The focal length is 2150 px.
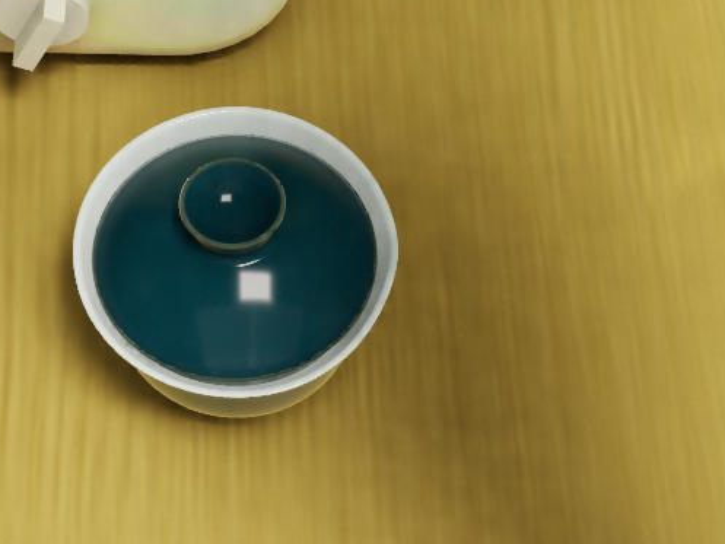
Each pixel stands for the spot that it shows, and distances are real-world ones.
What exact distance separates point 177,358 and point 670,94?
18.8 cm

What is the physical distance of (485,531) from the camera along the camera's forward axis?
57.3 cm

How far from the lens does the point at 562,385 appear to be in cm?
59.5

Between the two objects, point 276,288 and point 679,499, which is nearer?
point 276,288

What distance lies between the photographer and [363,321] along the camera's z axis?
0.549 meters

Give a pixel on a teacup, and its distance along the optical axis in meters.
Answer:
[282,126], 0.579 meters

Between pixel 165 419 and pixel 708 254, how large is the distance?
0.533 ft

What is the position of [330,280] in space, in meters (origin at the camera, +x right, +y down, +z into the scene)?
(-0.008, 0.002, 0.548)

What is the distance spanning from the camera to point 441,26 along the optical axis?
25.72 inches

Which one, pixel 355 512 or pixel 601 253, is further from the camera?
pixel 601 253

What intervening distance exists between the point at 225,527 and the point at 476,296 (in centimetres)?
9.8

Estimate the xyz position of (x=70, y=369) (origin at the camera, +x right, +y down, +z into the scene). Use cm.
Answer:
(-8.0, 2.7, 59.3)

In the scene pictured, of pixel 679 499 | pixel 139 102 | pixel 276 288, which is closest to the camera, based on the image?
pixel 276 288

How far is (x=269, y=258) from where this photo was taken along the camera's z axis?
542mm

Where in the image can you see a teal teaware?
(207,288)

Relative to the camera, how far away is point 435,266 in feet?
2.008

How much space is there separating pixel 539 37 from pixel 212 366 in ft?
0.568

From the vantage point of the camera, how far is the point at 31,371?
0.593m

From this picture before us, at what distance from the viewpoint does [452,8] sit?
65.7 cm
